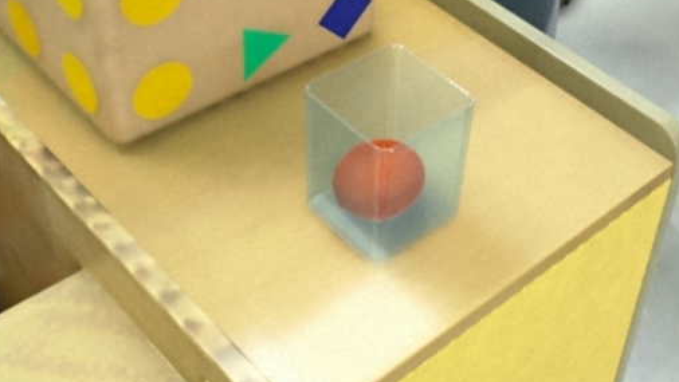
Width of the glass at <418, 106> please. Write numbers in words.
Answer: Eight centimetres
